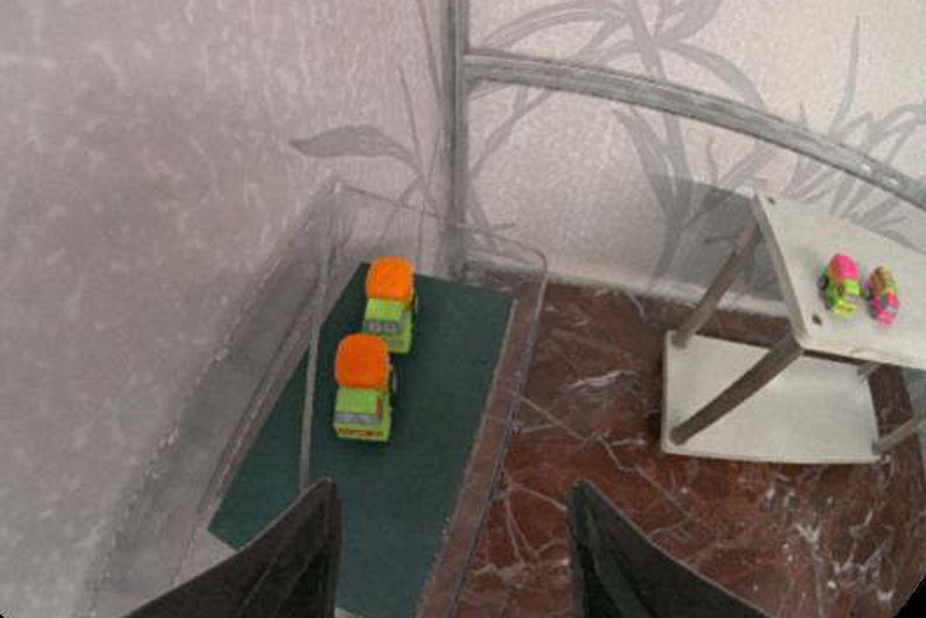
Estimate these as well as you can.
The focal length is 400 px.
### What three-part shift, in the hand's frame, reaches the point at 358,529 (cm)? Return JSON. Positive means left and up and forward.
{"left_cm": 4.6, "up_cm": -8.6, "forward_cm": 4.5}

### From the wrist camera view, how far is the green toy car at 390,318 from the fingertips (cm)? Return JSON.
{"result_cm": 13.1}

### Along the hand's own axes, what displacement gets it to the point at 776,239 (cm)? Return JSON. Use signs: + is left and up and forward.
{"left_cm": -30.7, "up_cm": 1.6, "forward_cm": 22.3}

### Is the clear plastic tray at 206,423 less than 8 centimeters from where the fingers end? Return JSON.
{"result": false}

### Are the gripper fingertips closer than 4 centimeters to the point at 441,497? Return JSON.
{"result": false}

